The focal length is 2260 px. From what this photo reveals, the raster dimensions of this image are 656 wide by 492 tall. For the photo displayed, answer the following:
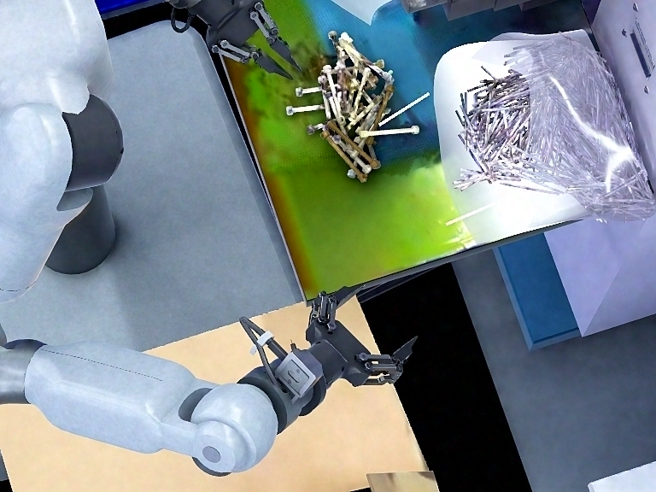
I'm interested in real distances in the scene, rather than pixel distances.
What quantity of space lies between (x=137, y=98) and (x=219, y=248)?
0.274m

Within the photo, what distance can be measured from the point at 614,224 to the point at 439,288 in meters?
0.589

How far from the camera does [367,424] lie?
295.7 centimetres

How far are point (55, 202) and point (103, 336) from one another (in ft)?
3.474

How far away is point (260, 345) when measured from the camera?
252.1 centimetres

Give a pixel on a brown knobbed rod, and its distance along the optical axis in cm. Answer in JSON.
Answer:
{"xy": [363, 177], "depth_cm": 289.0}

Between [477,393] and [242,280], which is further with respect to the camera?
[477,393]

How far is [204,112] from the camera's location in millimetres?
3525

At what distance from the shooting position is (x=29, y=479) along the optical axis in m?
2.930

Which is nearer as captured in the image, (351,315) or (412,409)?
(351,315)

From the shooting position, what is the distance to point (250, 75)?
9.655ft

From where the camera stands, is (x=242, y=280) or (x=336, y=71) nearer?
(x=336, y=71)

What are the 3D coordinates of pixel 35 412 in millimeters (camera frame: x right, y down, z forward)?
(-382, 218, 2955)

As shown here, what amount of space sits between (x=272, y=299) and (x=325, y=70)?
62.0cm

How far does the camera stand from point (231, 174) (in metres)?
3.499

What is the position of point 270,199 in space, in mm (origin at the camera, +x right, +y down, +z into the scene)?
(-74, -60, 2912)

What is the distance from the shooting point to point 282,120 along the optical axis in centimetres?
292.7

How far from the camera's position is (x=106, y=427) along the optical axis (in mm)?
2514
